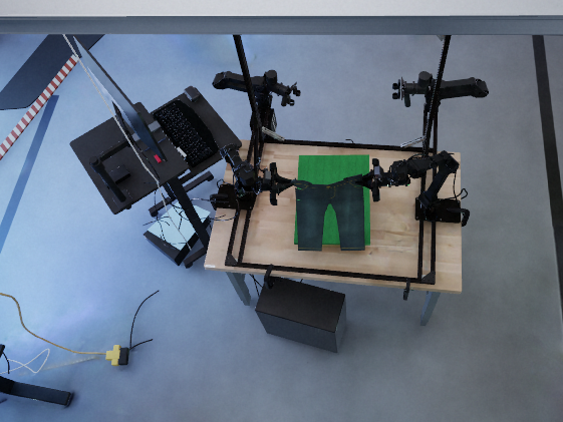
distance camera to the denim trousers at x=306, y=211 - 2.49 meters.
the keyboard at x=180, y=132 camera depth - 3.06 meters.
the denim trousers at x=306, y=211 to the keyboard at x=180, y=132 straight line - 0.97 meters.
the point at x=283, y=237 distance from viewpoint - 2.78 meters.
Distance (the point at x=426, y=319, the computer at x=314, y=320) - 0.71 meters.
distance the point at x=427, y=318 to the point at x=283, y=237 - 1.04 meters.
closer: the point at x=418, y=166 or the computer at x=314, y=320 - The point at x=418, y=166.
